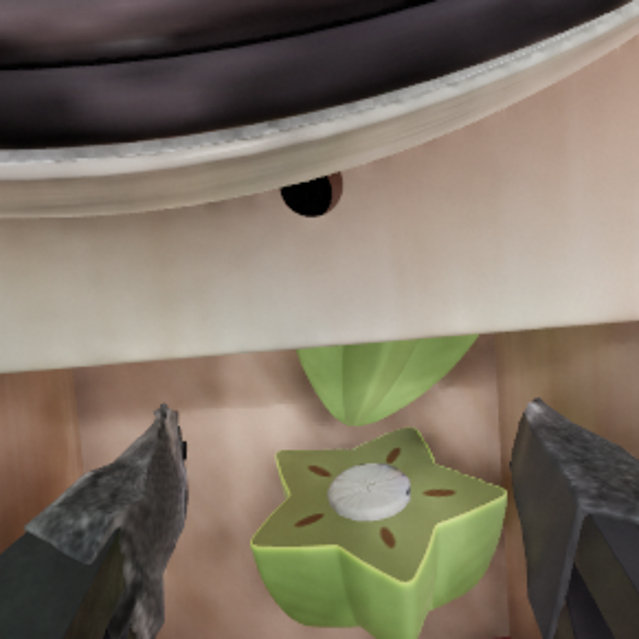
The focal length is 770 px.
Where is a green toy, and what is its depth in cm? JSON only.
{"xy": [405, 547], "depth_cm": 15.0}
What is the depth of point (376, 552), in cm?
15.0
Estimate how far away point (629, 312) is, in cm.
9.7
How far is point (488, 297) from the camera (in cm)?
9.4
